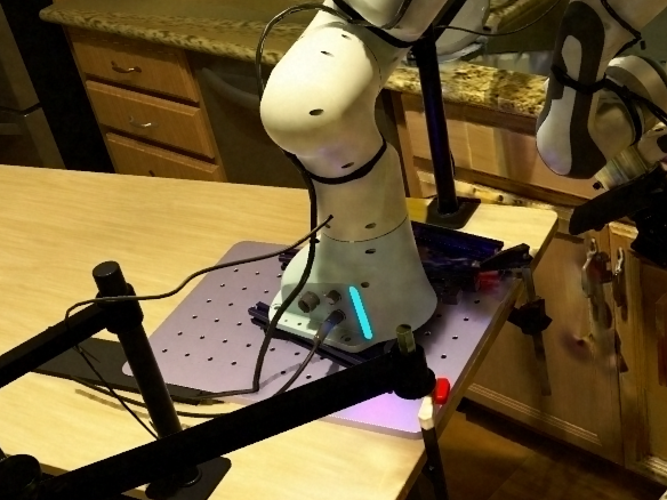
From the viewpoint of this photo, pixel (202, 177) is 264 cm away.
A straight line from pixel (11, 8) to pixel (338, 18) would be 178 cm long.
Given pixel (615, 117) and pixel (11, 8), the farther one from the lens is pixel (11, 8).
